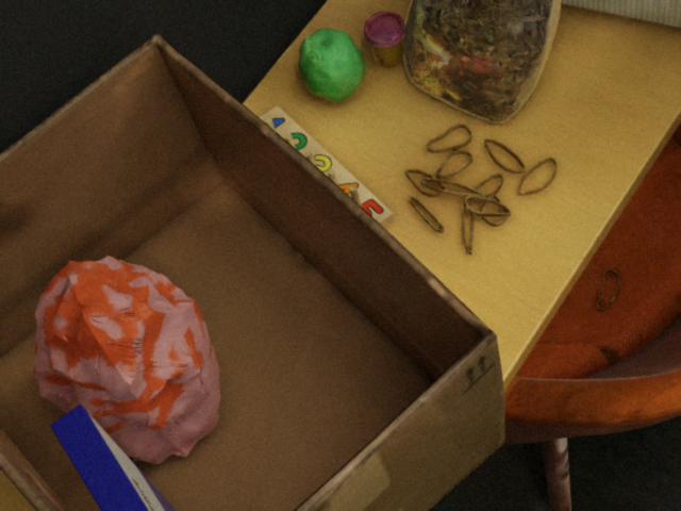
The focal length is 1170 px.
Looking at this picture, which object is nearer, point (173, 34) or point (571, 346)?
point (173, 34)

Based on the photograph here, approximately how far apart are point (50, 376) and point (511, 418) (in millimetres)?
495

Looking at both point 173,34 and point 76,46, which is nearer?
point 76,46

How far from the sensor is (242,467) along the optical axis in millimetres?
1189

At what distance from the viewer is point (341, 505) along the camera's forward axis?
926 mm

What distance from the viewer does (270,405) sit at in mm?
1217

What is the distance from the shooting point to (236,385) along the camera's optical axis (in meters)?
1.234

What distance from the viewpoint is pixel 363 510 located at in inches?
38.35

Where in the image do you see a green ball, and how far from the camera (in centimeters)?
(346, 67), 134.5 centimeters

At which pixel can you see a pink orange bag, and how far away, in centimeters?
[156,386], 105.2 centimeters

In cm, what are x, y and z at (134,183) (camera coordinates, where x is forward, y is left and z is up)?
(124.8, 21.9, 7.7)

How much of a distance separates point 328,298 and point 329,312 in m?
0.017

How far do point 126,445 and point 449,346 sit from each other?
34.3cm

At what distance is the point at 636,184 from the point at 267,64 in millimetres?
496

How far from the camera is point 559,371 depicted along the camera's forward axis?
150.7 cm

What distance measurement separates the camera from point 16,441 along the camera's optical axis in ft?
4.073

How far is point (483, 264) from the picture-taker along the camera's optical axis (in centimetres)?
125.8

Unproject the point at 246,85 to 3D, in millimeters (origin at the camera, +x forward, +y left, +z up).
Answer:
(1477, 119, 214)

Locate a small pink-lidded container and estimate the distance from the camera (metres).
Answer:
(386,58), 1.384 metres

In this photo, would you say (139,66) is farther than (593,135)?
No
